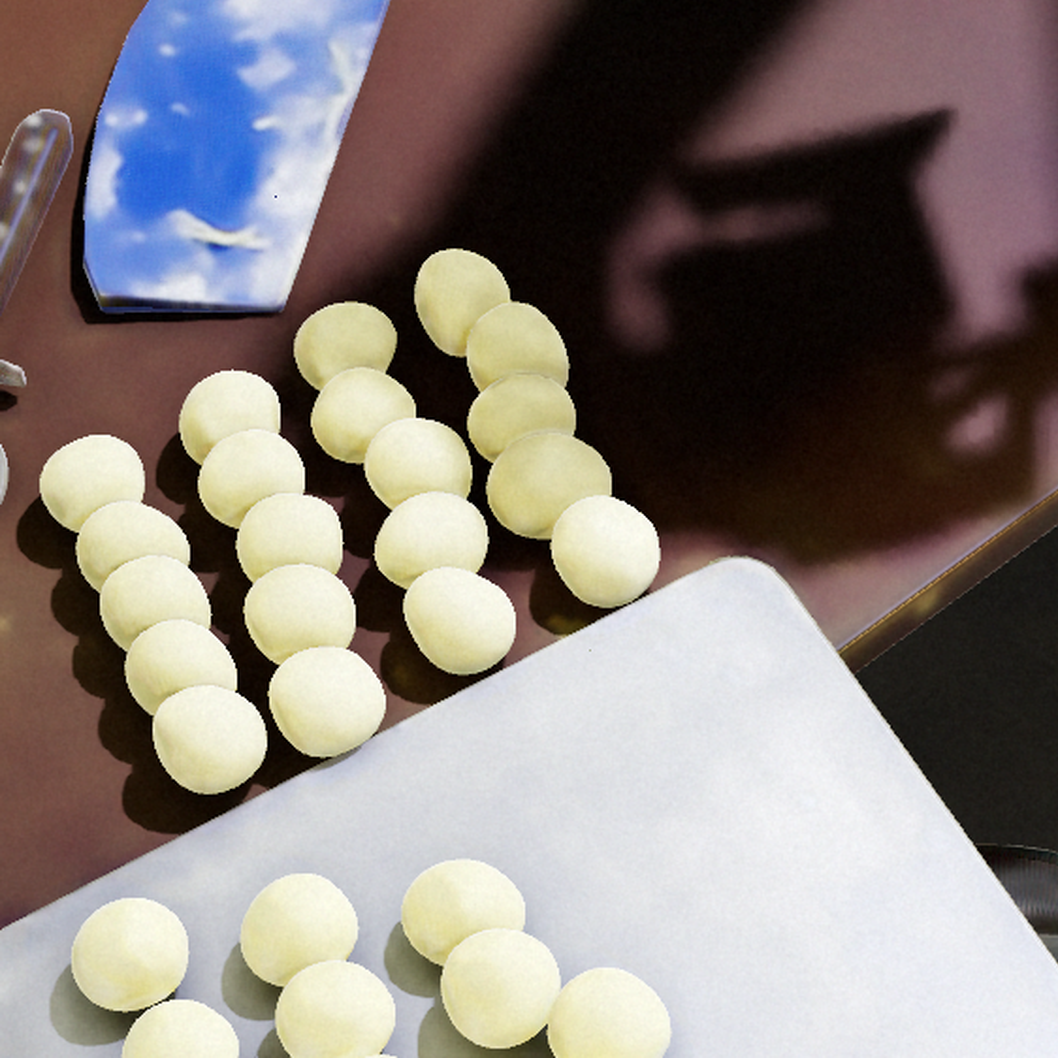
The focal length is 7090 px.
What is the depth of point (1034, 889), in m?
2.452
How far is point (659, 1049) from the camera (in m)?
2.030
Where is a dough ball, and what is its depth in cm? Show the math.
Location: (415, 458)
Endpoints: (365, 469), (468, 453)
Size in pixels = √((468 - 365)² + (469 - 453)²) = 104 px
Real size ≈ 3.2 cm
Distance from the camera = focal length · real size / size in pixels = 7090 · 3.2 / 104 = 218.2 cm
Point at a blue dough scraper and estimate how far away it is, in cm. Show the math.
Location: (166, 160)
Endpoints: (103, 98), (329, 176)
Size in pixels = √((329 - 103)² + (176 - 98)²) = 239 px
Real size ≈ 7.7 cm
Distance from the camera = focal length · real size / size in pixels = 7090 · 7.7 / 239 = 228.4 cm
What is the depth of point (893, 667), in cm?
309.5
